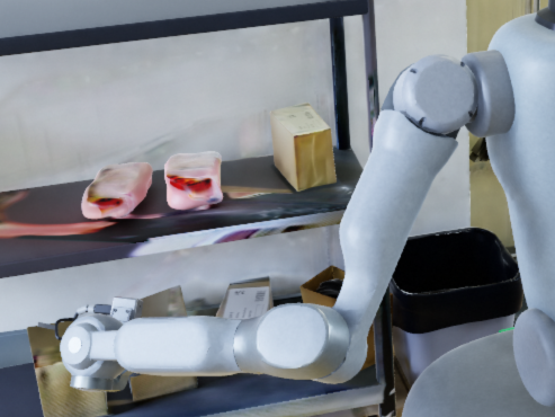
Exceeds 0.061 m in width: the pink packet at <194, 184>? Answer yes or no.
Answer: yes
